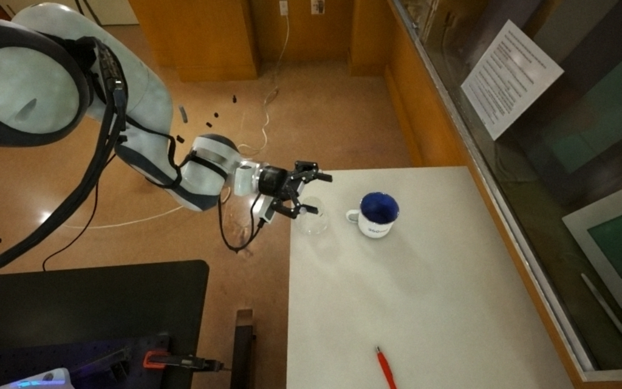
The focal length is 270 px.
[request] Please report the distance between the lens and the red pen at (384, 364). I need it in mm.
[reply] 539
[request] Is the white mug at (380, 205) set back farther from the camera than the surface at (47, 384)?
[reply] Yes.
[request] Which is nearest the camera out of the surface at (265, 197) and the surface at (16, 271)?
[reply] surface at (265, 197)
[request] In three-dimensional space, how far apart are the surface at (47, 384) and the surface at (168, 267) in mm?
[reply] 248
[request] Estimate the camera's range to the surface at (184, 247). I need it in mm.
[reply] 1558
[request] How much distance separates the camera from the surface at (225, 173) in mm?
[reply] 614
[request] Work out how far the surface at (168, 267) is from the camera's viewpoint. I need it in mm.
[reply] 607
[request] Tell me the distance from the viewpoint to the surface at (542, 333). I need it in mm.
[reply] 577
